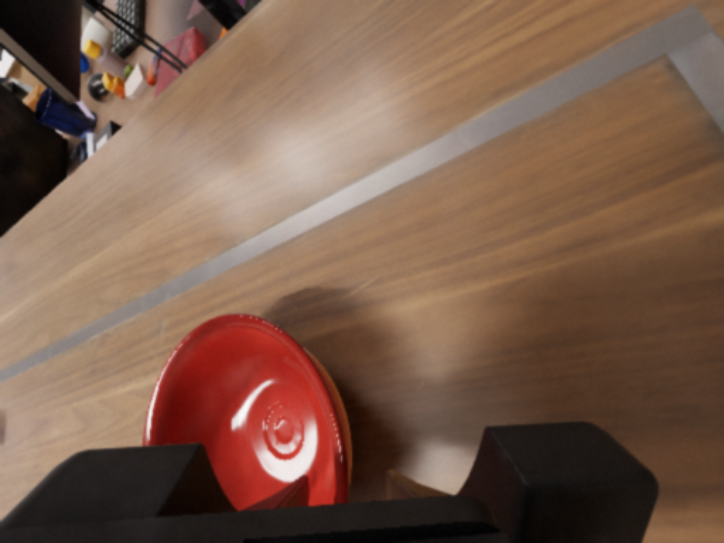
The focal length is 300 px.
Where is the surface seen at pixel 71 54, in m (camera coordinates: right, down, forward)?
(-0.438, -0.327, 0.453)

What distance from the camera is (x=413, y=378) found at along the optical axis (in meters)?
0.178

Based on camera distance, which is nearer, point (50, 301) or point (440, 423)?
point (440, 423)

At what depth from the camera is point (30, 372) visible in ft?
1.370

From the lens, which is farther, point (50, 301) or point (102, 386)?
point (50, 301)

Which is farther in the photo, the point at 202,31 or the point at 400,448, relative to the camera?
the point at 202,31

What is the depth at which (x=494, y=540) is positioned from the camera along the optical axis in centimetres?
3.3

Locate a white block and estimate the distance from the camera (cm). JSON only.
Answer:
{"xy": [139, 85], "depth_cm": 64.7}

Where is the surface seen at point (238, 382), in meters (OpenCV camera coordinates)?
(-0.092, 0.082, 0.223)

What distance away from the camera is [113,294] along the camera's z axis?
34.9 cm

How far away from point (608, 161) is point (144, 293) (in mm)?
401

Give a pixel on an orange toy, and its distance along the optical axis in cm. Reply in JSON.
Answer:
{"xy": [115, 82], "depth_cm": 67.1}

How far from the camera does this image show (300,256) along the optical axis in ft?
0.761

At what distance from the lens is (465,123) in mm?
188

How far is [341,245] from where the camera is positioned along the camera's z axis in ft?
0.710

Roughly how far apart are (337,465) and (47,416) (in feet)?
1.511

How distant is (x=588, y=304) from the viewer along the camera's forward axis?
0.146 m

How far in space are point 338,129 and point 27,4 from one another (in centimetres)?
49.8

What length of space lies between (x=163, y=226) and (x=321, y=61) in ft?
0.765
